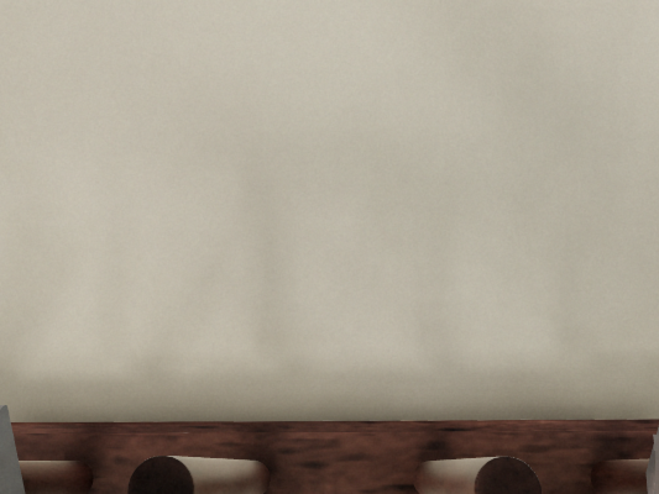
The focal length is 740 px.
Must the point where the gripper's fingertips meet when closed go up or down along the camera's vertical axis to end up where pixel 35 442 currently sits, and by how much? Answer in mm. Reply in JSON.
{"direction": "down", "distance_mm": 20}

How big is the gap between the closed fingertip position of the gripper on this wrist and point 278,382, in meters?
0.107

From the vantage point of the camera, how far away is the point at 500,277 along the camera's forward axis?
0.619 feet

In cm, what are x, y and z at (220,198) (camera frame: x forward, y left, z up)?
(19.6, 2.9, 1.3)

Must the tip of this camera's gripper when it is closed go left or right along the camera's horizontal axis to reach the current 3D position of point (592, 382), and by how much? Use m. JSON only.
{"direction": "right", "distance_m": 0.064}

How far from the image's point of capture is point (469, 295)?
0.188 meters

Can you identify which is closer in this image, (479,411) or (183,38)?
(479,411)

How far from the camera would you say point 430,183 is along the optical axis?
0.196 meters

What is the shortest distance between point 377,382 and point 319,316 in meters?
0.022

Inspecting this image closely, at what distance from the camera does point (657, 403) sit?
179mm

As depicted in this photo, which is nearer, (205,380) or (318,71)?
(205,380)

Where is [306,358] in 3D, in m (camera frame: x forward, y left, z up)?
(0.184, 0.006, -0.028)

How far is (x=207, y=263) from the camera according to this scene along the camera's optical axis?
191mm

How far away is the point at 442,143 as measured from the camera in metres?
0.199

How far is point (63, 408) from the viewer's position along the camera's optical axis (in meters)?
0.181

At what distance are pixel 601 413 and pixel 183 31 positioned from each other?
0.494 feet

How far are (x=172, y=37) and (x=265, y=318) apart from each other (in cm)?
8.5

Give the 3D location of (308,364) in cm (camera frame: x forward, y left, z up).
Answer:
(18.3, 0.5, -2.9)

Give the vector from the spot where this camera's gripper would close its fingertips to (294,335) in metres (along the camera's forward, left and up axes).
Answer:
(0.109, 0.009, 0.000)

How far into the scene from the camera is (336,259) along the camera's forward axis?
0.191 m

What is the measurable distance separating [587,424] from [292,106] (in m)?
0.110

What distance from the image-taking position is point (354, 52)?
20.7 centimetres

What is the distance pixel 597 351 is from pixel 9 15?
185 millimetres
